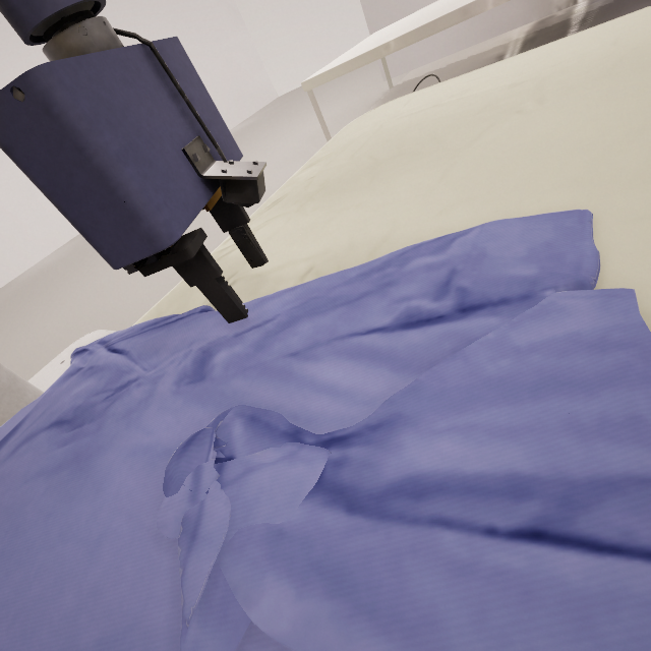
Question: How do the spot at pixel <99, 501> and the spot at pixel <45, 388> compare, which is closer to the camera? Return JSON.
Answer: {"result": "spot at pixel <99, 501>"}

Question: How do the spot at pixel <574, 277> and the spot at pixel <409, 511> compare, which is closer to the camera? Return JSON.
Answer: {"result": "spot at pixel <409, 511>"}

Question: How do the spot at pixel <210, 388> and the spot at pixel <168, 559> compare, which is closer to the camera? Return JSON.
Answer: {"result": "spot at pixel <168, 559>"}

